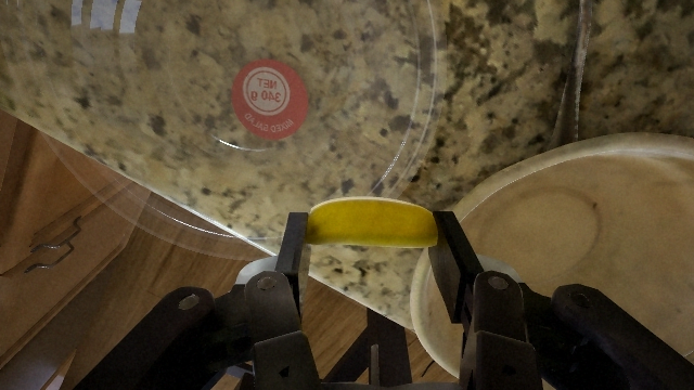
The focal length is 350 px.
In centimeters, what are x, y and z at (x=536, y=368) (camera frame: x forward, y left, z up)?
(6.7, -3.6, -3.4)

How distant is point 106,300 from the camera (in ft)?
5.082

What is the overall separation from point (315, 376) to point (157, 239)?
1.533 meters

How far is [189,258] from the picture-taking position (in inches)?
56.25

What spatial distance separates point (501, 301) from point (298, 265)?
0.184ft

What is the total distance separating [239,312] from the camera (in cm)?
9.1

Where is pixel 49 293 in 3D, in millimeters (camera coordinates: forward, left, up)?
(856, 737, -243)

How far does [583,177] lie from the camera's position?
0.236 meters

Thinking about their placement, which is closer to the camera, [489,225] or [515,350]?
[515,350]

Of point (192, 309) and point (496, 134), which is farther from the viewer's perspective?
point (496, 134)

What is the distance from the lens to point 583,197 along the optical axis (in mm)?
243

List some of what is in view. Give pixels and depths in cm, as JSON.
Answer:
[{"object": "silver fork", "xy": [572, 96], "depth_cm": 21.0}, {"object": "lemon slice", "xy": [357, 222], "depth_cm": 12.2}]

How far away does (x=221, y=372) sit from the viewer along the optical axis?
9.6 cm

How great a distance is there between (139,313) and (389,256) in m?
1.706

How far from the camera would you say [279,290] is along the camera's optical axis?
0.298 ft

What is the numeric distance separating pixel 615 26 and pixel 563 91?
41 mm

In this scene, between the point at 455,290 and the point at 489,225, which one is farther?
the point at 489,225

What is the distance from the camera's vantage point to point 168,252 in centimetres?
141.9
